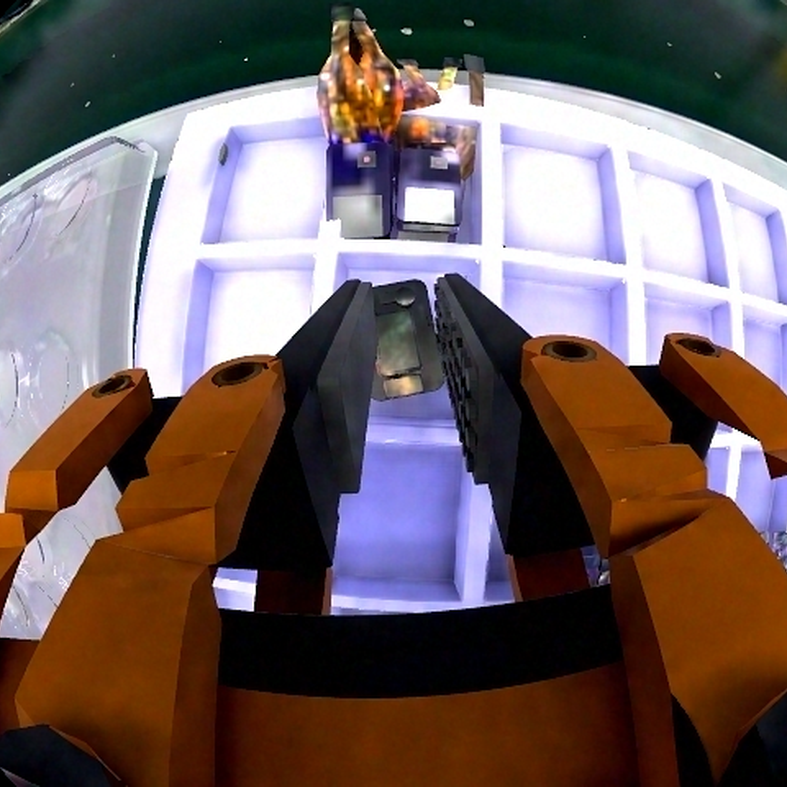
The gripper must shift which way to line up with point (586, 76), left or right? right
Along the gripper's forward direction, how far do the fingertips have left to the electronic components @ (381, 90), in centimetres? 3.5
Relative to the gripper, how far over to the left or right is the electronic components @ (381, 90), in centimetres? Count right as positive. -0.7
